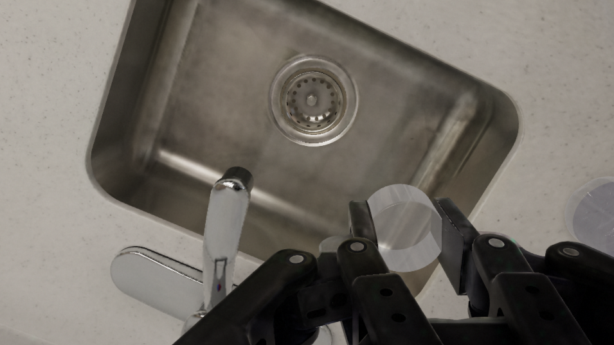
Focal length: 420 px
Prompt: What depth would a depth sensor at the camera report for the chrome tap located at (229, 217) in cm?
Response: 26.9 cm

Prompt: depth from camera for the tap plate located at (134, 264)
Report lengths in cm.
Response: 44.1 cm

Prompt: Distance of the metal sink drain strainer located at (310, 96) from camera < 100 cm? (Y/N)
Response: Y

